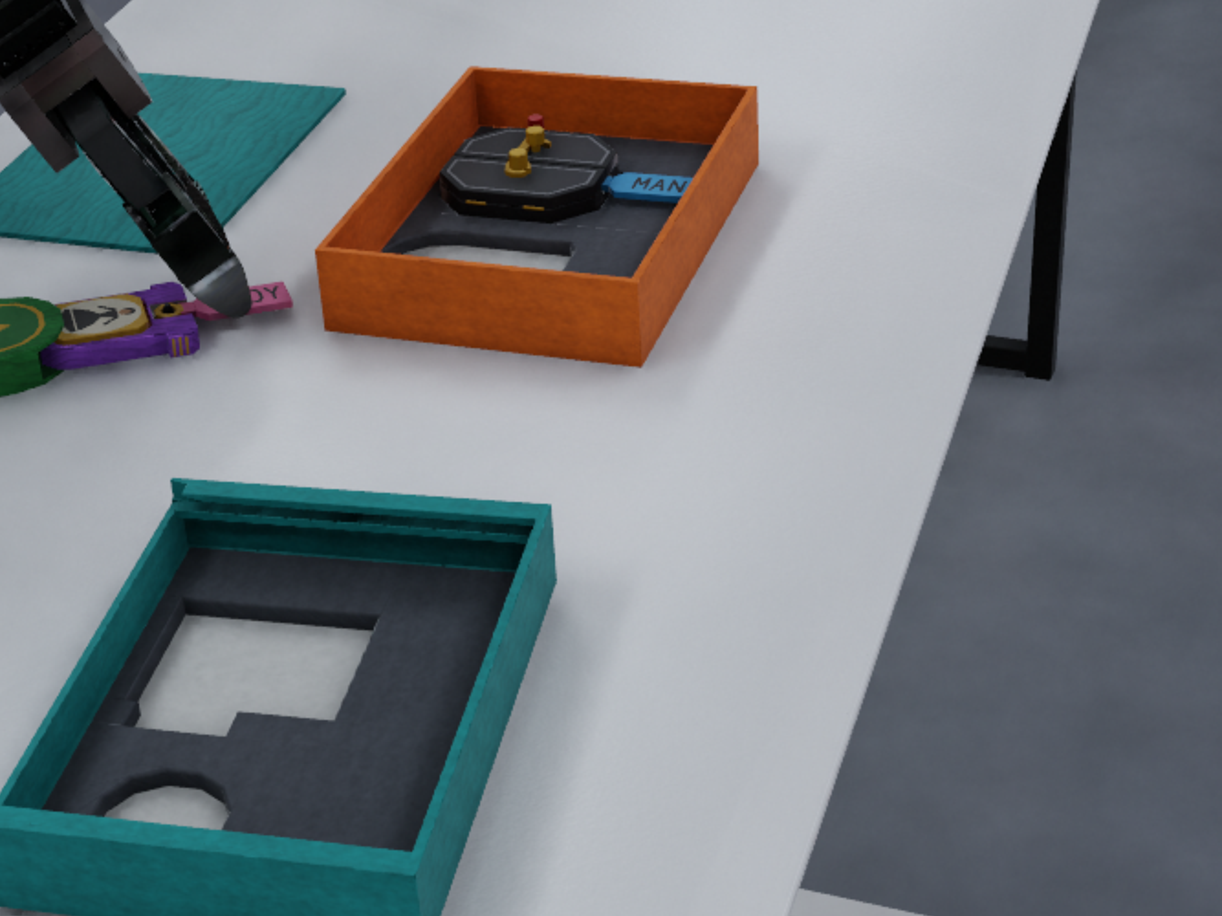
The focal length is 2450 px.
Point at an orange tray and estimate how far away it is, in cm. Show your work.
Pixel: (623, 288)
Endpoints: (366, 189), (719, 229)
Size in the image = sqrt((719 - 366)^2 + (229 - 189)^2) = 355 px
Actual size: about 17.7 cm
Depth = focal length * actual size / size in the image = 2450 * 17.7 / 355 = 122.2 cm
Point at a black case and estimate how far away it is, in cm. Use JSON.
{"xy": [499, 184], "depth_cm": 125.2}
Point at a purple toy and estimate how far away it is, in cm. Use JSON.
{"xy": [185, 336], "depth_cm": 117.9}
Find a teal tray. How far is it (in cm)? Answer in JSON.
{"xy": [277, 775], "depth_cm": 88.9}
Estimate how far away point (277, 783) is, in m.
0.886
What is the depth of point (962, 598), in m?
2.249
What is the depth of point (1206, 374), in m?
2.534
